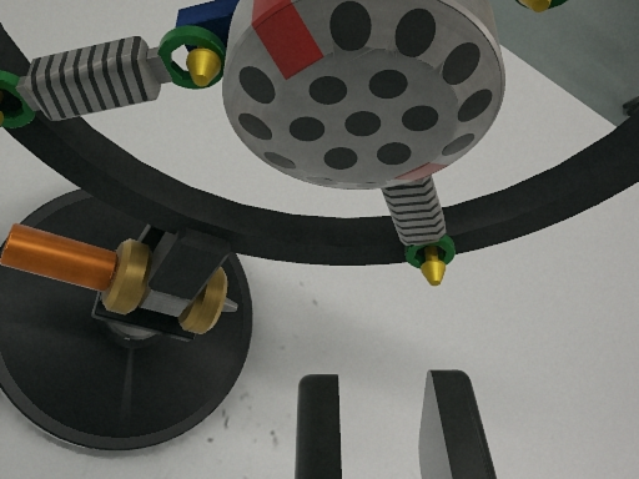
### the depth at the surface at (64, 39)?
A. 173 millimetres B. 358 millimetres
B

### I need to know: is the ring near (100, 166) nearer the camera than the surface at (175, 101) is?
A. No B. Yes
B

### Out of the surface at (453, 412) and the spring near (92, 70), which one is the farther away?
A. the spring near (92, 70) B. the surface at (453, 412)
A

### What's the distance to the surface at (419, 44) from the camera position?
A. 128 millimetres B. 77 millimetres
A

### Camera-to-surface at (350, 293) range?
A. 407 millimetres B. 696 millimetres C. 1192 millimetres
A

### distance camera the surface at (564, 66)
A. 900 millimetres B. 1835 millimetres
B

### What's the camera's distance to the surface at (241, 109)?
A. 78 millimetres B. 146 millimetres C. 275 millimetres D. 516 millimetres
B

